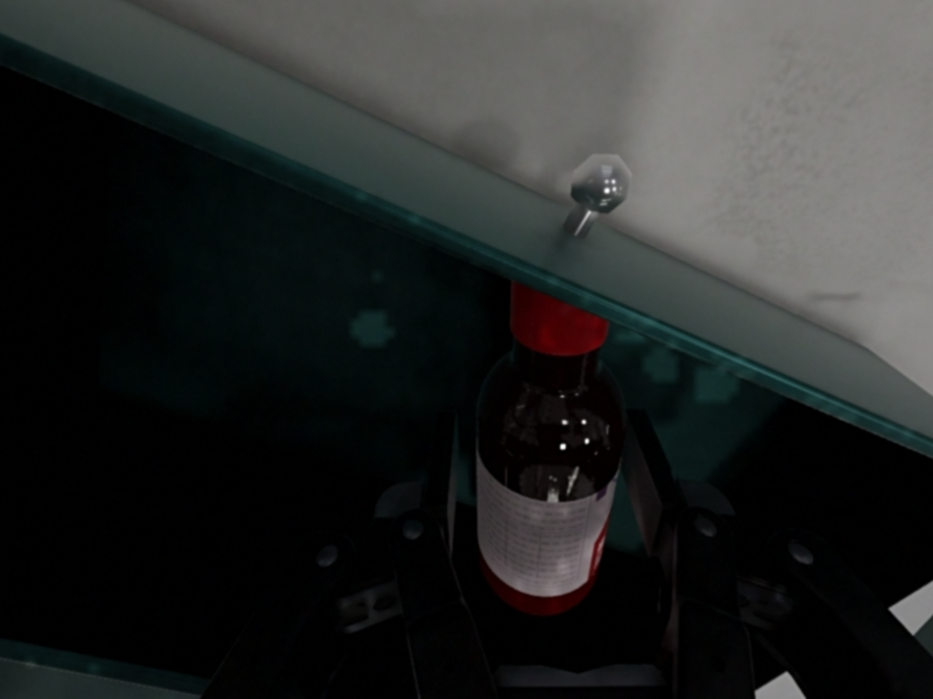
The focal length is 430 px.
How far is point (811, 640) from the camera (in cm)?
9.9
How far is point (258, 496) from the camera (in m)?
0.15
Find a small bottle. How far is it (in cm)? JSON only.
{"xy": [544, 478], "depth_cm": 11.0}
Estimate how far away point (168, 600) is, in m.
0.12
